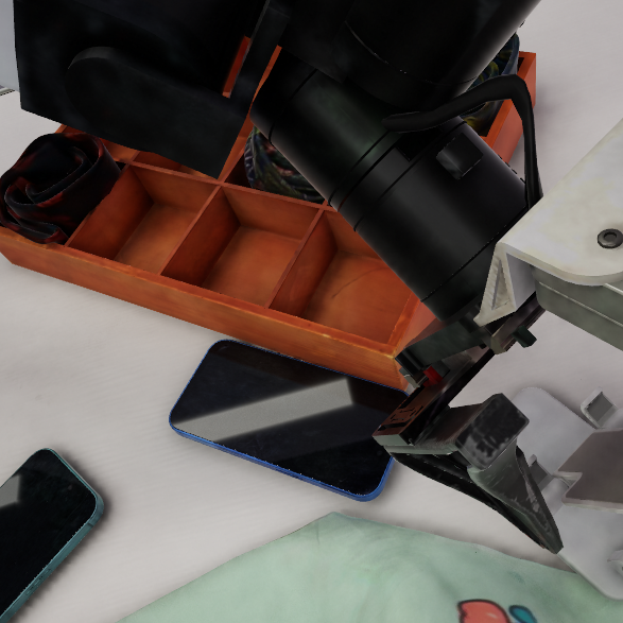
* **camera proximity the surface at (583,175) vs the surface at (454,76):** The surface at (583,175).
* **camera proximity the surface at (207,463) vs the black coiled strip at (61,169):** The surface at (207,463).
* **camera proximity the surface at (215,457) vs the surface at (505,584):** The surface at (505,584).
* **camera proximity the surface at (19,72) vs the surface at (489,582):** The surface at (19,72).
* **the surface at (454,76) to the black coiled strip at (61,169) dist:** 41.7 cm.
